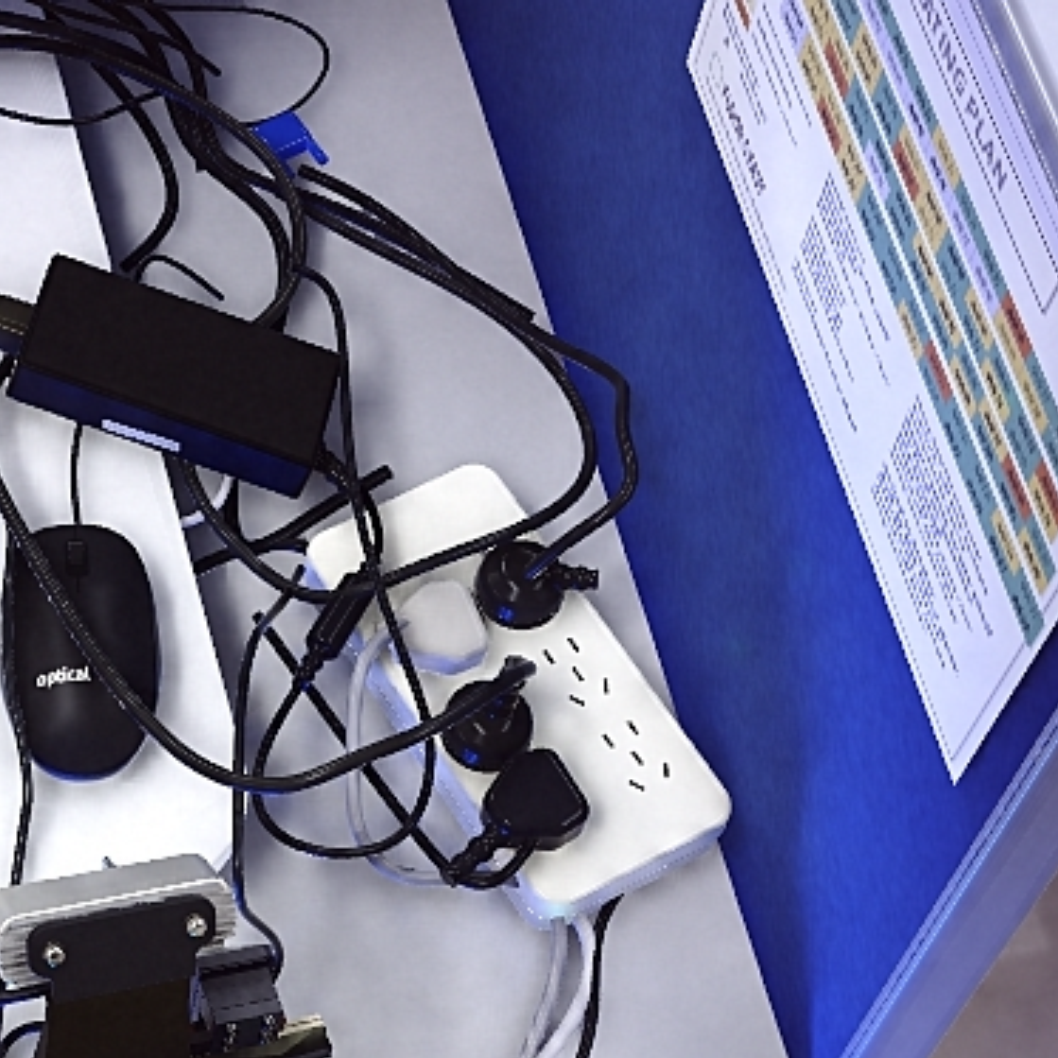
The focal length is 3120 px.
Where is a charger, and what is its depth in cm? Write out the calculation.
Pixel: (80, 347)
Edges: (28, 323), (326, 429)
Apparent span = sqrt((326 - 28)^2 + (429 - 323)^2) = 316 px
Physical span ≈ 12.8 cm
Distance = focal length * physical span / apparent span = 3120 * 12.8 / 316 = 126.4 cm
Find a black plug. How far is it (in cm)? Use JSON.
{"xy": [537, 784], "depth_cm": 120.4}
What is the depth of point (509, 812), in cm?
119.8
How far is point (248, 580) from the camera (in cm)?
130.7
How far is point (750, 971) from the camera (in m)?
1.224
